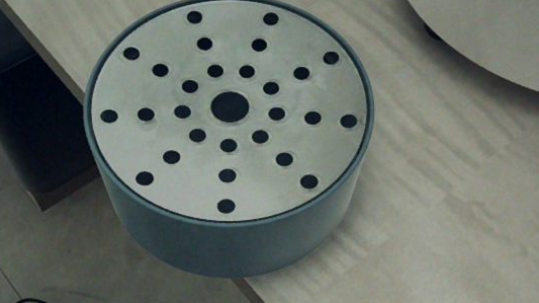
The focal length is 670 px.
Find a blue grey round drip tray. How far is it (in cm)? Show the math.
Pixel: (162, 237)
Edges: (87, 137), (370, 137)
Size in pixels = 370 - 87 = 283 px
Physical size: about 11.5 cm
Distance = focal length * physical size / size in pixels = 670 * 11.5 / 283 = 27.2 cm
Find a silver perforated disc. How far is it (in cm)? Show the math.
Pixel: (296, 38)
Edges: (92, 111), (366, 111)
Size in pixels = 366 - 92 = 274 px
Physical size: about 11.1 cm
Distance = focal length * physical size / size in pixels = 670 * 11.1 / 274 = 27.1 cm
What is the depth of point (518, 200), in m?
0.311
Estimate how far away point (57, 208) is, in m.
1.142
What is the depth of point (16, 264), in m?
1.092
